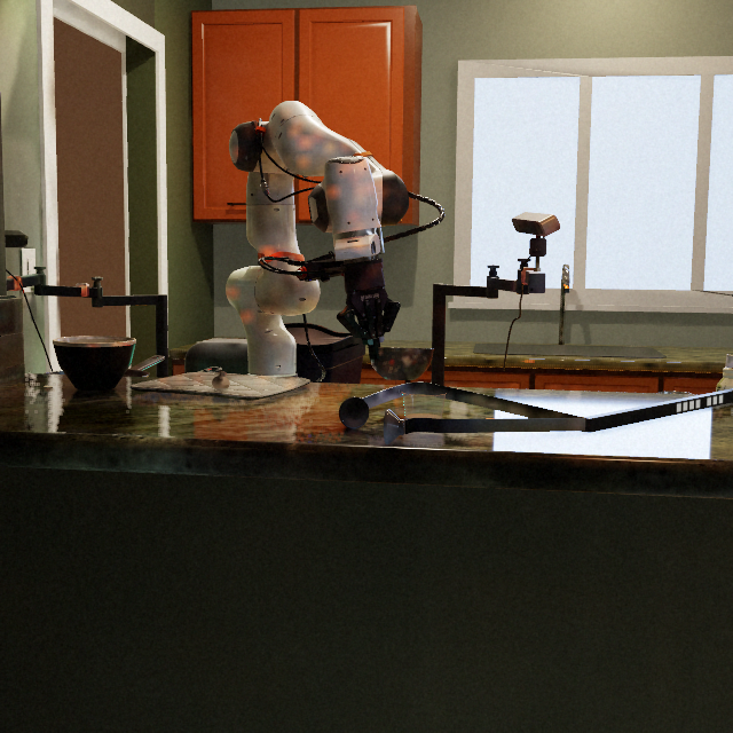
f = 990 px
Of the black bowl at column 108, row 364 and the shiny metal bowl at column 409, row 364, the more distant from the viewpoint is the shiny metal bowl.
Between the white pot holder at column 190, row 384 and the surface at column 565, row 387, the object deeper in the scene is the surface at column 565, row 387.
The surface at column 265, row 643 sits 1.3m from the camera.
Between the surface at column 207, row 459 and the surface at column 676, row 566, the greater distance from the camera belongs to the surface at column 676, row 566.
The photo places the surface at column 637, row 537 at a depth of 1.3m.
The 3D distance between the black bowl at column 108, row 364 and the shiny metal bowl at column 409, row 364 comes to 0.6m.
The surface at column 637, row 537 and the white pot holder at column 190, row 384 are 0.6m apart.
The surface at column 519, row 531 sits 1.3m from the camera.
